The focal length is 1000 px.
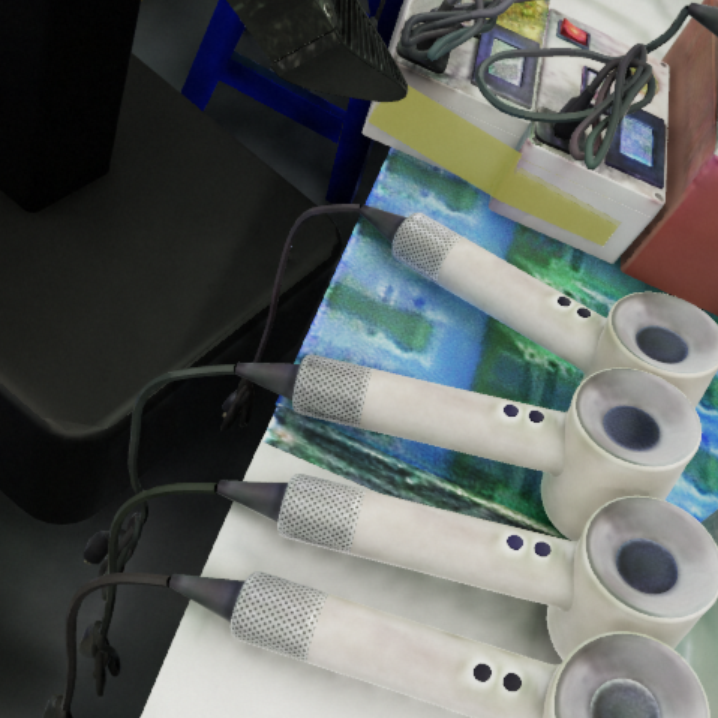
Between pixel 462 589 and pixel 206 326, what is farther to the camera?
pixel 206 326

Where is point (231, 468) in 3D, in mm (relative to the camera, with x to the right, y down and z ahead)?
(-201, 173, 1580)

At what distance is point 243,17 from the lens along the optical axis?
34.0cm

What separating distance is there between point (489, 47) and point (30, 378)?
0.668 m

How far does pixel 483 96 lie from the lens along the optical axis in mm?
790

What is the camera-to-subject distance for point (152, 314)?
130.6cm

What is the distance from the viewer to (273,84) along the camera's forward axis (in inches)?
74.67

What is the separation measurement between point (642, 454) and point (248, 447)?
1091 mm

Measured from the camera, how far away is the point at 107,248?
134.5 centimetres

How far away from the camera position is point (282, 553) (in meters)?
0.583

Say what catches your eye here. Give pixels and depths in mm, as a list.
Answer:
- white hair dryer (507,294): 698 mm

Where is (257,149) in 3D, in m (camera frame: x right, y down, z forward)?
(-0.201, -0.413, 2.036)

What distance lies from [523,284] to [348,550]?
240 mm

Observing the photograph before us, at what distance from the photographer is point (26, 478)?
1260 millimetres

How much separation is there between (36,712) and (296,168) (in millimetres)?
1171

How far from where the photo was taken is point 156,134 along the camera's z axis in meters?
1.502

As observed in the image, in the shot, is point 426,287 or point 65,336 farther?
point 65,336

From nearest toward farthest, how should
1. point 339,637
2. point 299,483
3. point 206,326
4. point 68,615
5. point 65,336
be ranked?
point 339,637 < point 299,483 < point 68,615 < point 65,336 < point 206,326
